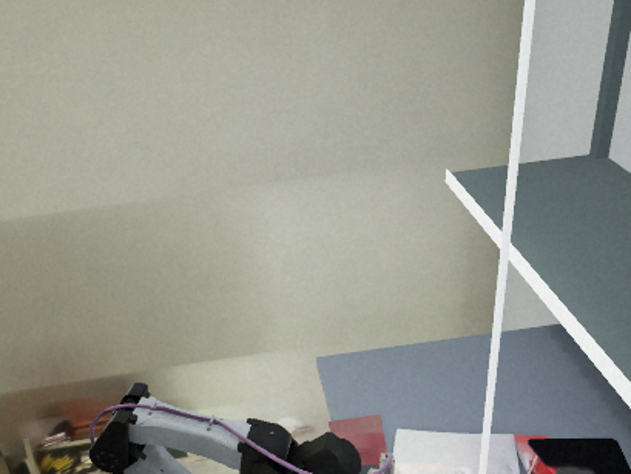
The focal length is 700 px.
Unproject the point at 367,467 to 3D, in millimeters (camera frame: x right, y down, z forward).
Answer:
(108, 478, 1433)

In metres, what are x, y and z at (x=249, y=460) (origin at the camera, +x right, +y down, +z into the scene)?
(-0.098, 0.334, 1.017)

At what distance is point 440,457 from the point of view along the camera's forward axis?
140.7 centimetres

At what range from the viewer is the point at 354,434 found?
4.981 ft

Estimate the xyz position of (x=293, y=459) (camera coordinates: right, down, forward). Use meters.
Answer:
(-0.032, 0.338, 1.040)

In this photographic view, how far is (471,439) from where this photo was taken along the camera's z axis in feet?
4.820

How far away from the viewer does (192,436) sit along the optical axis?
1027 millimetres

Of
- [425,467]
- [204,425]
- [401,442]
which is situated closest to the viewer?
[204,425]

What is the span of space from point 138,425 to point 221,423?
0.414 feet

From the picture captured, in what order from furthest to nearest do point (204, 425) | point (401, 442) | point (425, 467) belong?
point (401, 442) > point (425, 467) > point (204, 425)

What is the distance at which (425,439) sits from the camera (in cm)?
147.6

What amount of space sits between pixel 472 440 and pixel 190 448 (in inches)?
26.64

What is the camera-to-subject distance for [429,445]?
1452mm

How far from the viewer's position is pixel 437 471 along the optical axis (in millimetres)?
1366

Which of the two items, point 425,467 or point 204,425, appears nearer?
point 204,425

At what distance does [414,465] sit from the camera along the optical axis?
139.1 centimetres

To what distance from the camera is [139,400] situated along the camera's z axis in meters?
1.059

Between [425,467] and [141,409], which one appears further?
[425,467]

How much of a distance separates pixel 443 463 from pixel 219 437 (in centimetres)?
55.9

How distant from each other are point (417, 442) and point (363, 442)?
11.4 centimetres

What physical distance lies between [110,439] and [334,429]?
623 millimetres

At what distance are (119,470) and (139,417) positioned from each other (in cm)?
11.0
